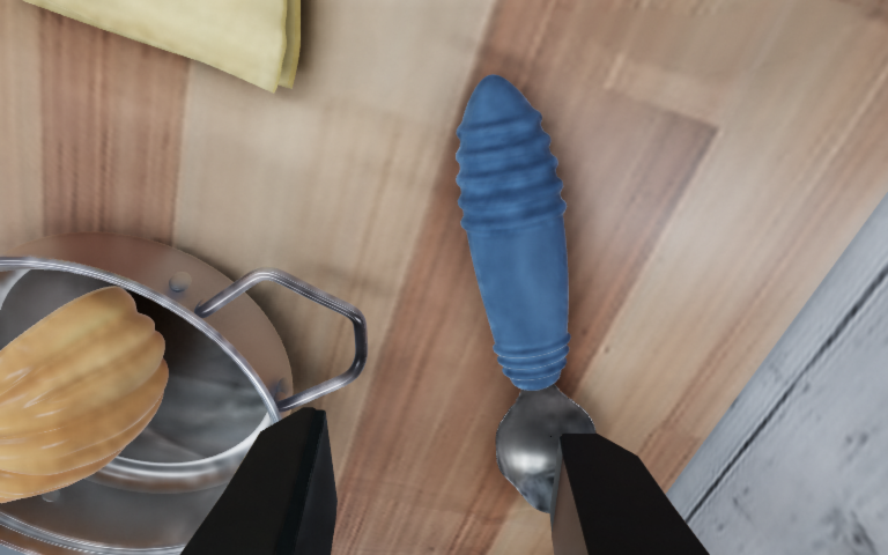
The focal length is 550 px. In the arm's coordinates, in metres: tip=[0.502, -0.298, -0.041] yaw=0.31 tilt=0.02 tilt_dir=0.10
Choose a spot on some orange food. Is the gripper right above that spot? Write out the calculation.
Orange food: at (75, 417)
Going straight down, the gripper lands at: (439, 308)
Error right in the image ≈ -0.076 m
Error up in the image ≈ -0.002 m
Image right, in the arm's axes = (cos(yaw), sin(yaw)) = (cos(0.31), sin(0.31)) = (0.952, 0.305)
Image up, in the arm's axes = (-sin(yaw), cos(yaw)) = (-0.305, 0.952)
Move = error right × image right + error up × image up = -0.076 × (0.952, 0.305) + (-0.002) × (-0.305, 0.952) = (-0.072, -0.025) m
Target = tip + move = (0.502, -0.298) + (-0.072, -0.025) = (0.430, -0.323) m
Length of the move = √((-0.072)² + (-0.025)²) = 0.076 m
Lined up (within 0.02 m)? 0.076 ≥ 0.02, so no
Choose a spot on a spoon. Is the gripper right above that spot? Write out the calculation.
Spoon: at (502, 211)
Going straight down, the gripper lands at: (439, 308)
Error right in the image ≈ 0.014 m
Error up in the image ≈ 0.034 m
Image right, in the arm's axes = (cos(yaw), sin(yaw)) = (cos(0.31), sin(0.31)) = (0.952, 0.305)
Image up, in the arm's axes = (-sin(yaw), cos(yaw)) = (-0.305, 0.952)
Move = error right × image right + error up × image up = 0.014 × (0.952, 0.305) + 0.034 × (-0.305, 0.952) = (0.003, 0.037) m
Target = tip + move = (0.502, -0.298) + (0.003, 0.037) = (0.505, -0.261) m
Length of the move = √(0.003² + 0.037²) = 0.037 m
Lined up (within 0.02 m)? 0.037 ≥ 0.02, so no
